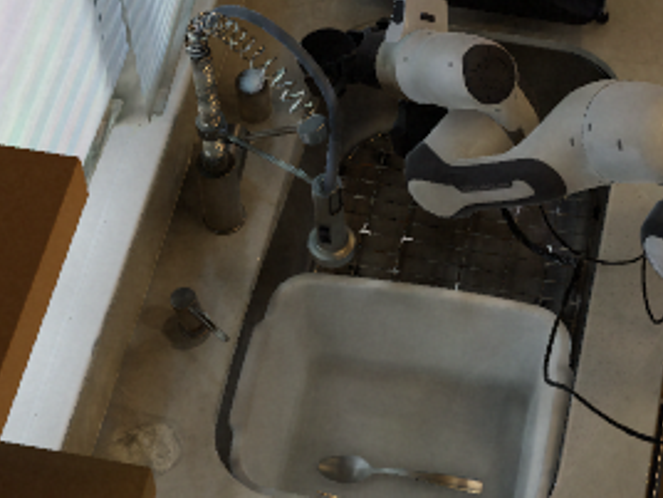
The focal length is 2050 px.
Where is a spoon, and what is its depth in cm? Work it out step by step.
Pixel: (345, 467)
Edges: (319, 467), (477, 479)
Apparent span = sqrt((477 - 319)**2 + (479 - 467)**2) = 158 px
Real span ~ 19.6 cm
Depth = focal length * real span / apparent span = 2050 * 19.6 / 158 = 254.3 cm
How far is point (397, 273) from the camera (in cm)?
275.1
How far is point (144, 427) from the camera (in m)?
2.34
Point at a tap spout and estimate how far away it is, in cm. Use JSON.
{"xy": [327, 251], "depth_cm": 225.8}
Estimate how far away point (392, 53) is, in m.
2.39
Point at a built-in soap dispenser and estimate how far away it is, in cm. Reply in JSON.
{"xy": [186, 313], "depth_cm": 236.2}
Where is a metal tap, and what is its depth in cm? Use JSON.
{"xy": [216, 179], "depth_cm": 240.8}
